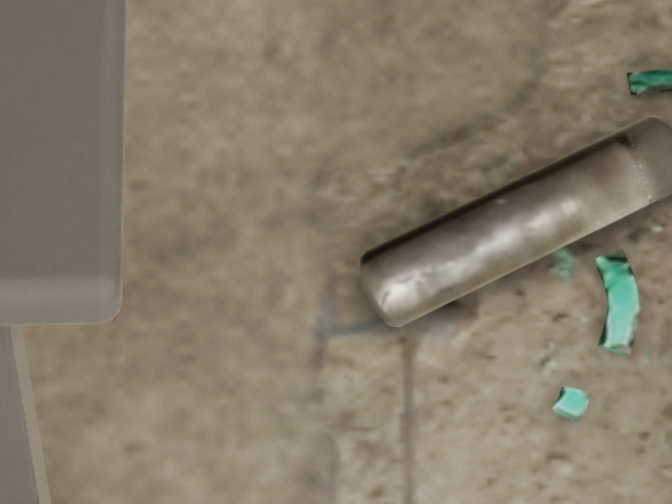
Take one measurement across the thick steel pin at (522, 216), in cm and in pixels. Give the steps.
Physical size ≈ 3.5 cm
Edge pixels: (506, 183), (541, 256)
Apparent size = sqrt((541 - 506)^2 + (256 - 183)^2) = 81 px
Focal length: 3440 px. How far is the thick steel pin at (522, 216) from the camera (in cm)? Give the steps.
Depth = focal length * physical size / apparent size = 3440 * 3.5 / 81 = 148.6 cm
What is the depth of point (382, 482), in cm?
144.5
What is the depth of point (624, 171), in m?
1.501
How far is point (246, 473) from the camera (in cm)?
144.6
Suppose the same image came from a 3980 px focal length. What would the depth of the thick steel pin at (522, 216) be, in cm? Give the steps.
Depth = focal length * physical size / apparent size = 3980 * 3.5 / 81 = 172.0 cm
